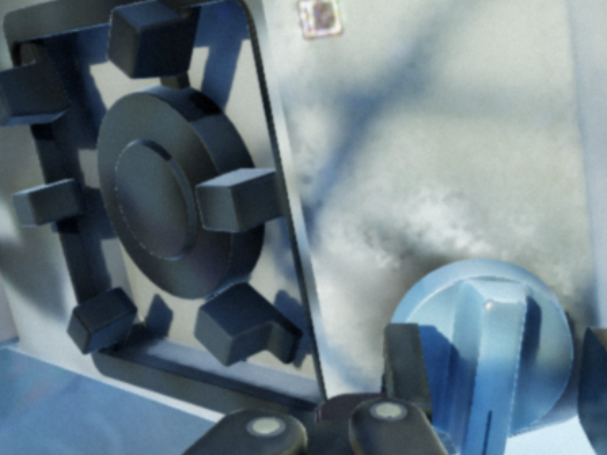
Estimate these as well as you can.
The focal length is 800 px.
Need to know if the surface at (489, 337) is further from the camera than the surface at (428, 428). Yes
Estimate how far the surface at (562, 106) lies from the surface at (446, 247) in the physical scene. approx 39 mm
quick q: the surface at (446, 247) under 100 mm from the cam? No
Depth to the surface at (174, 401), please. I'd say 247 mm.
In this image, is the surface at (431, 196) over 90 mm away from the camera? Yes
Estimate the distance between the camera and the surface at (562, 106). Estimated at 167 mm.
